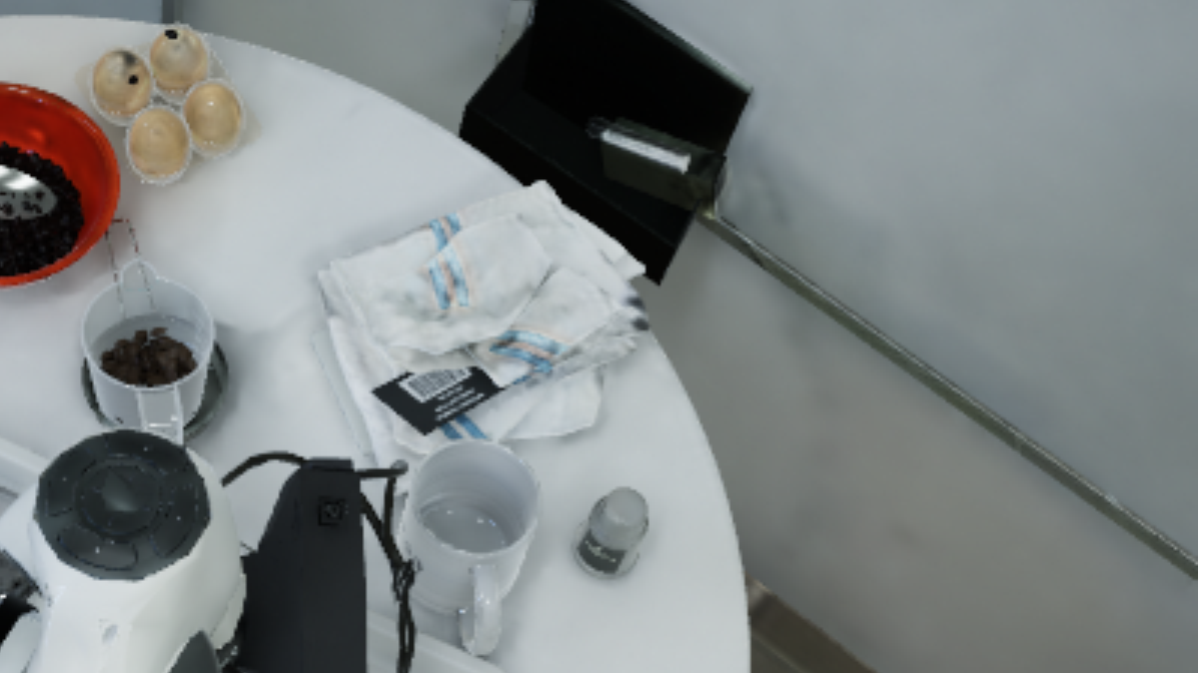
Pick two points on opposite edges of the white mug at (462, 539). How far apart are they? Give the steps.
Actual size ≈ 7.7 cm
Edge pixels: (402, 519), (521, 560)
Size in the image = √((521 - 402)² + (560 - 519)²) = 126 px
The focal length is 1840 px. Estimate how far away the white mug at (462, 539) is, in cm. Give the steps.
Depth = focal length · actual size / size in the image = 1840 · 7.7 / 126 = 112.4 cm
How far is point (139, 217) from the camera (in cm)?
128.9
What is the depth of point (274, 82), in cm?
135.5
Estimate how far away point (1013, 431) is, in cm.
150.2
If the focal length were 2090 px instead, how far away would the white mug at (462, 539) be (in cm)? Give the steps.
Depth = focal length · actual size / size in the image = 2090 · 7.7 / 126 = 127.7 cm
